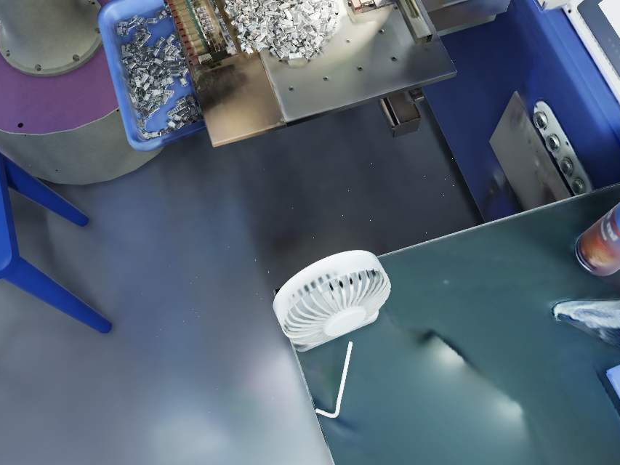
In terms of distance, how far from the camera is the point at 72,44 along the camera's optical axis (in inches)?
54.79

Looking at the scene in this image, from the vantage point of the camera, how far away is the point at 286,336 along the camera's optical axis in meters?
1.498

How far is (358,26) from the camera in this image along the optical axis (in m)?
0.871

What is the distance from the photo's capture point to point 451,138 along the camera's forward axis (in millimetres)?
1501

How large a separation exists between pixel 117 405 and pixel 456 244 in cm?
98.1

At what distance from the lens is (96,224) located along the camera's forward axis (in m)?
1.617

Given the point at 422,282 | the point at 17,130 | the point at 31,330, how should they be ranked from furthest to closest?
the point at 31,330
the point at 17,130
the point at 422,282

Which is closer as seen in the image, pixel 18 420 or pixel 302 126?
pixel 18 420

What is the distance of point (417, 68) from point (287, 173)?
2.775 feet

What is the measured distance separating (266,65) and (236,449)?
921 millimetres

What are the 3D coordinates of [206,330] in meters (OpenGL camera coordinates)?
(-0.255, -0.240, -1.508)

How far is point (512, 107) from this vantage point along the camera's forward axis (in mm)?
1149

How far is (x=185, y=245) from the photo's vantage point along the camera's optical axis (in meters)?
1.591

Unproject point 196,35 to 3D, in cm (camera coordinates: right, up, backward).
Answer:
(-15.7, 27.2, -85.2)

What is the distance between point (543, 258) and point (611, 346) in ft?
0.447

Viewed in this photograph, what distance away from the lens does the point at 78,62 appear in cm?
140.8
